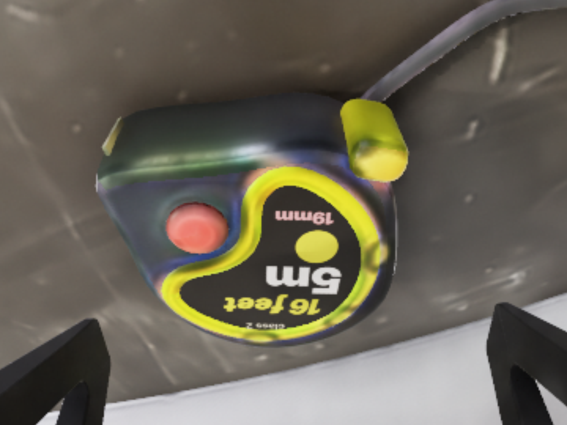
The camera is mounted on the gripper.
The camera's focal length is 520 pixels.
Weighing the point at (11,252) against the tape measure seen at (229,233) for camera distance, the nearer is the tape measure seen at (229,233).
Weighing the point at (41,370) against the point at (81,84) for camera distance, the nearer is the point at (41,370).
Weighing the point at (111,276) against the point at (163,271) for camera distance, the nearer is the point at (163,271).
Seen from the camera, the point at (216,92) lies at a depth of 140 mm.
The distance between the lens and the point at (134,216) is 123 mm.
